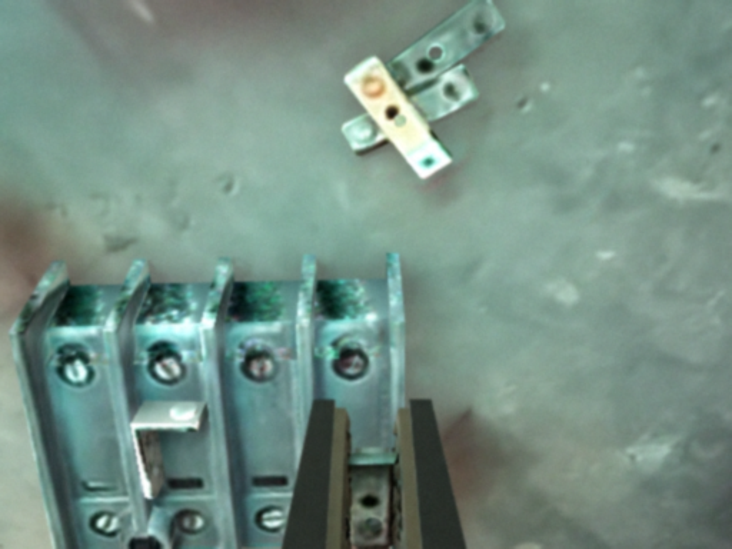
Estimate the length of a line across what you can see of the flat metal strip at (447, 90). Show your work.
Real size ≈ 1.3 cm
Edges: (415, 107), (471, 79)
Size in pixels = sqrt((471 - 415)^2 + (107 - 79)^2) = 63 px
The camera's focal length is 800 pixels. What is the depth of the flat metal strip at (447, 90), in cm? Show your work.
Distance = focal length * real size / size in pixels = 800 * 1.3 / 63 = 16.5 cm
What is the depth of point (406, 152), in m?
0.174
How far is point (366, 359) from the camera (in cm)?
18.0
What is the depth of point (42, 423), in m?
0.178
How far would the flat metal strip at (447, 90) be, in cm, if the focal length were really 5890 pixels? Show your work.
Distance = focal length * real size / size in pixels = 5890 * 1.3 / 63 = 121.5 cm
